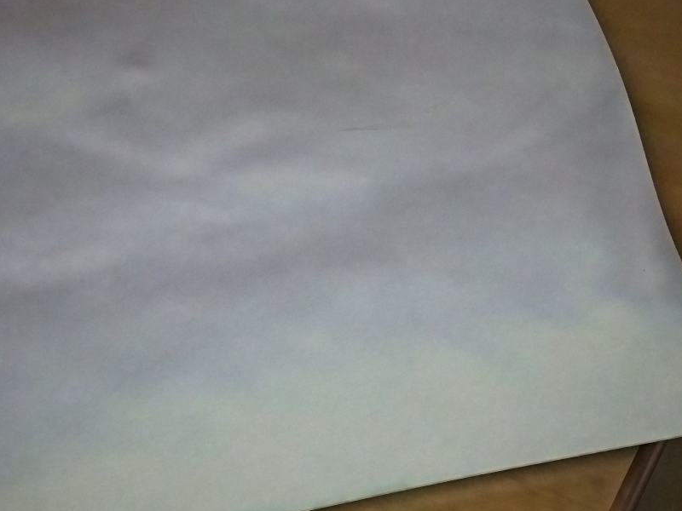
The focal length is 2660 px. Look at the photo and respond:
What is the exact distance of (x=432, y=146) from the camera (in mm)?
406

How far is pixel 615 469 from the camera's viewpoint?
37.3 centimetres

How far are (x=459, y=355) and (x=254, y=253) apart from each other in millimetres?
34

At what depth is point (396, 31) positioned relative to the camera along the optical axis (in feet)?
1.386

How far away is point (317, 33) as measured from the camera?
1.381 feet

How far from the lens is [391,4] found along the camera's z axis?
426mm

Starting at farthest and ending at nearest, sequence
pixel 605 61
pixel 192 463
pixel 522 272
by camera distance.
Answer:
pixel 605 61
pixel 522 272
pixel 192 463

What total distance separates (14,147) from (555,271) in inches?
3.28

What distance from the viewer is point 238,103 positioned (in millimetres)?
410

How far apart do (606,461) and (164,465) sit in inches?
2.45

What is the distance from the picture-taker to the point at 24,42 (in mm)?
414

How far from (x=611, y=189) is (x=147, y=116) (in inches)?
2.81

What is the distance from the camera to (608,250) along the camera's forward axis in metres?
0.395

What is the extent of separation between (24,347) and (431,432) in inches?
2.31

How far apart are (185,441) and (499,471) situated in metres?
0.044

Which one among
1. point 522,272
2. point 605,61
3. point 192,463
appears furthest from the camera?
point 605,61

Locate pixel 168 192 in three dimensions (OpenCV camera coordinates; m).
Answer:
(-0.026, -0.009, 0.397)

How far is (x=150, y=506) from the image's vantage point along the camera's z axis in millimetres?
359

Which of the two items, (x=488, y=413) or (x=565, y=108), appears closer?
(x=488, y=413)

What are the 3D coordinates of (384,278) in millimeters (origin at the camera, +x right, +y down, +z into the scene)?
(6, 3, 388)

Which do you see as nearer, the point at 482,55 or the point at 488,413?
the point at 488,413

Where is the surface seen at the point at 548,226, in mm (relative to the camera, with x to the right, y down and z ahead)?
(31, -4, 397)

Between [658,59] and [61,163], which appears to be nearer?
[61,163]
